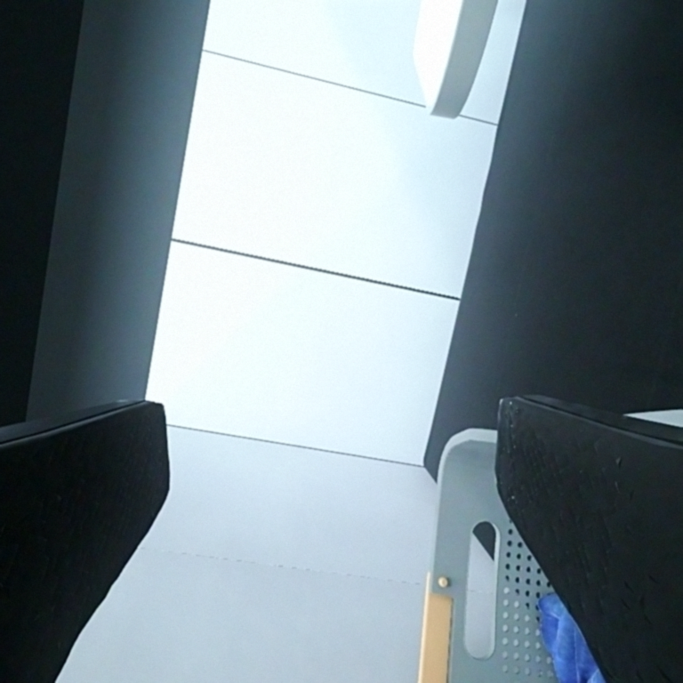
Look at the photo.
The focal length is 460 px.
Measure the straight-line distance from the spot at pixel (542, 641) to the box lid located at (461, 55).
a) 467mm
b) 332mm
a) 467mm
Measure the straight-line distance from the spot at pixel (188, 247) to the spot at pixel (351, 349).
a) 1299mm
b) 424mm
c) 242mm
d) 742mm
b) 424mm
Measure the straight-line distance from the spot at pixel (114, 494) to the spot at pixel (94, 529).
7mm
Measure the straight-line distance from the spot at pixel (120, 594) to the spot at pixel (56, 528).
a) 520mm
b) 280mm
a) 520mm
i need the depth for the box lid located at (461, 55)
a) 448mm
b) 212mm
b) 212mm
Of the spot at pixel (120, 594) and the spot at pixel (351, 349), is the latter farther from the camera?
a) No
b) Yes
b) Yes
